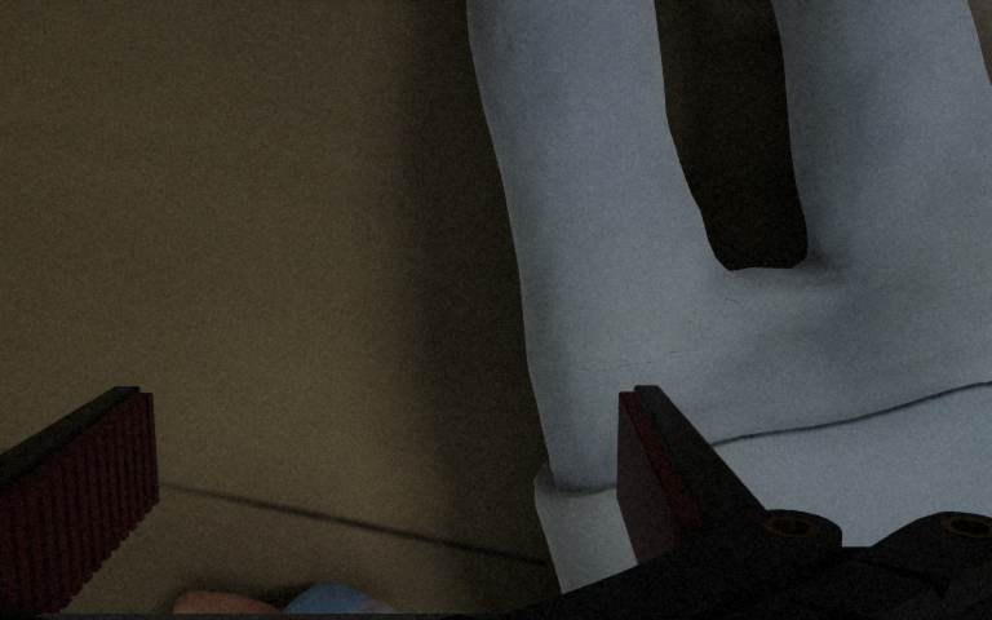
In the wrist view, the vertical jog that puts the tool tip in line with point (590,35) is 0.083 meters up.
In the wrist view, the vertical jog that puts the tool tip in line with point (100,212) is 0.029 meters up.
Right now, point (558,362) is 0.086 meters from the gripper tips.
